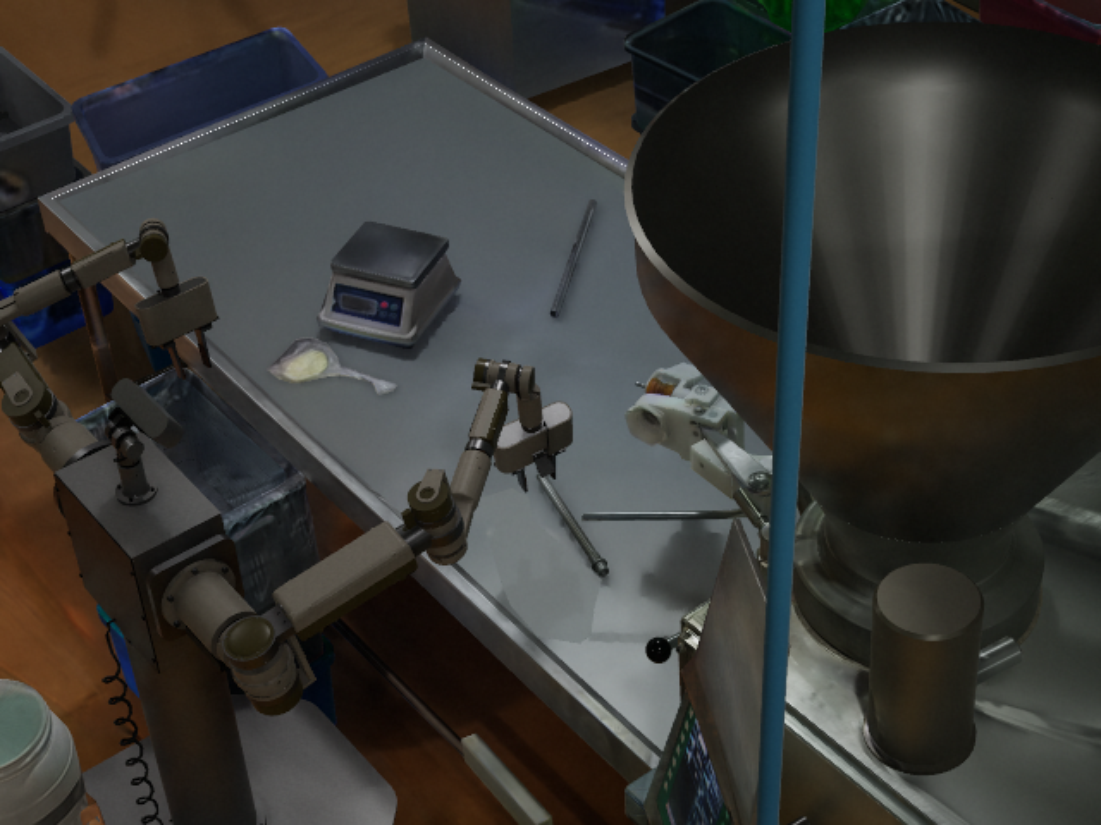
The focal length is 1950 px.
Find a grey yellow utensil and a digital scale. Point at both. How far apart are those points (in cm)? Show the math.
Grey yellow utensil: pixel (289, 366), depth: about 402.7 cm
Digital scale: pixel (382, 267), depth: about 406.5 cm
Offset in the image plane: about 28.2 cm
Depth offset = 406.5 - 402.7 = 3.8 cm
Straight-line distance = sqrt(offset in the image plane^2 + depth offset^2) = sqrt(28.2^2 + 3.8^2) = 28.5 cm
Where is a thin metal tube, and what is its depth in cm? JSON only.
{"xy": [590, 207], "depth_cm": 442.9}
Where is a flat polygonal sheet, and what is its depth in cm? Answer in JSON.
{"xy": [542, 564], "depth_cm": 357.6}
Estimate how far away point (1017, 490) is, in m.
2.414
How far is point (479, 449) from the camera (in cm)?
322.3
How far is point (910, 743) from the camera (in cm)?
258.6
